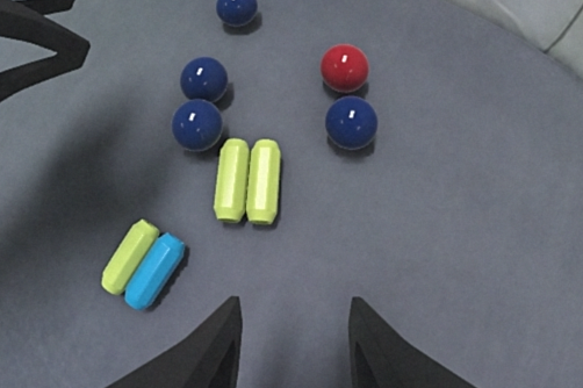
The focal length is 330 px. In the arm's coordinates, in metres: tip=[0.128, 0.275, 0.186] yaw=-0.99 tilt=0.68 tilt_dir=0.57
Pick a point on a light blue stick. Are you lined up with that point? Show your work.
Light blue stick: at (146, 284)
Spot straight below the gripper: (294, 297)
Error right in the image ~ -0.089 m
Error up in the image ~ 0.005 m
Image right, in the arm's axes = (cos(yaw), sin(yaw)) = (cos(-0.99), sin(-0.99)) = (0.549, -0.836)
Image up, in the arm's axes = (-sin(yaw), cos(yaw)) = (0.836, 0.549)
Move = error right * image right + error up * image up = -0.089 * (0.549, -0.836) + 0.005 * (0.836, 0.549) = (-0.045, 0.077) m
New position = tip + move = (0.128, 0.275) + (-0.045, 0.077) = (0.083, 0.352) m
Distance to move = sqrt((-0.045)**2 + 0.077**2) = 0.089 m
Lined up (within 0.02 m)? 0.089 >= 0.02, so no
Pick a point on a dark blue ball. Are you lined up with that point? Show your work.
Dark blue ball: at (234, 8)
Spot straight below the gripper: (294, 297)
Error right in the image ~ -0.047 m
Error up in the image ~ 0.205 m
Image right, in the arm's axes = (cos(yaw), sin(yaw)) = (cos(-0.99), sin(-0.99)) = (0.549, -0.836)
Image up, in the arm's axes = (-sin(yaw), cos(yaw)) = (0.836, 0.549)
Move = error right * image right + error up * image up = -0.047 * (0.549, -0.836) + 0.205 * (0.836, 0.549) = (0.146, 0.152) m
New position = tip + move = (0.128, 0.275) + (0.146, 0.152) = (0.274, 0.427) m
Distance to move = sqrt(0.146**2 + 0.152**2) = 0.211 m
Lined up (within 0.02 m)? 0.211 >= 0.02, so no
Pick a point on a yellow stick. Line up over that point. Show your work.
Yellow stick: at (231, 152)
Spot straight below the gripper: (294, 297)
Error right in the image ~ -0.039 m
Error up in the image ~ 0.087 m
Image right, in the arm's axes = (cos(yaw), sin(yaw)) = (cos(-0.99), sin(-0.99)) = (0.549, -0.836)
Image up, in the arm's axes = (-sin(yaw), cos(yaw)) = (0.836, 0.549)
Move = error right * image right + error up * image up = -0.039 * (0.549, -0.836) + 0.087 * (0.836, 0.549) = (0.051, 0.080) m
New position = tip + move = (0.128, 0.275) + (0.051, 0.080) = (0.179, 0.355) m
Distance to move = sqrt(0.051**2 + 0.080**2) = 0.095 m
Already lined up (within 0.02 m)? 0.095 >= 0.02, so no
